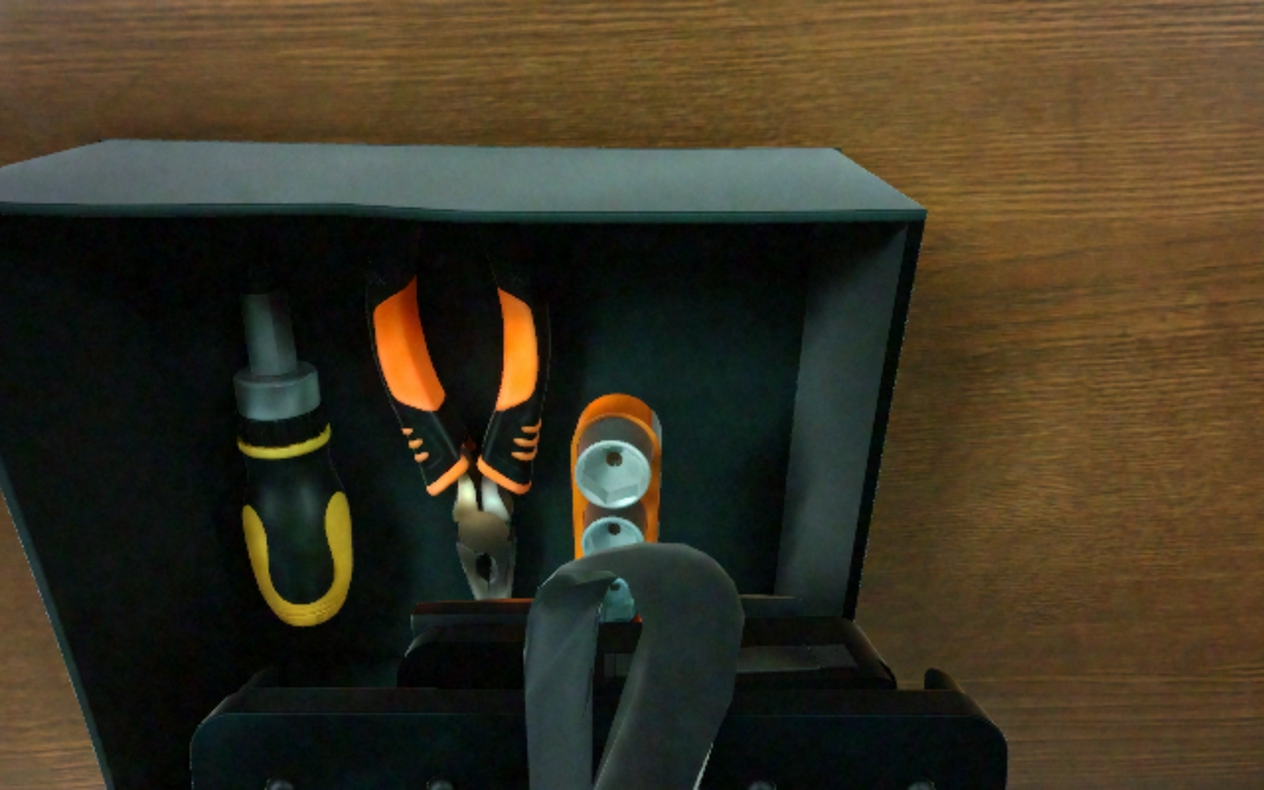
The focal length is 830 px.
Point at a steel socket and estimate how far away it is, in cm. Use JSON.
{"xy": [615, 455], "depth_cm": 18.6}
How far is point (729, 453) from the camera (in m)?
0.266
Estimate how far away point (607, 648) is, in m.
0.118
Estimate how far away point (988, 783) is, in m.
0.103
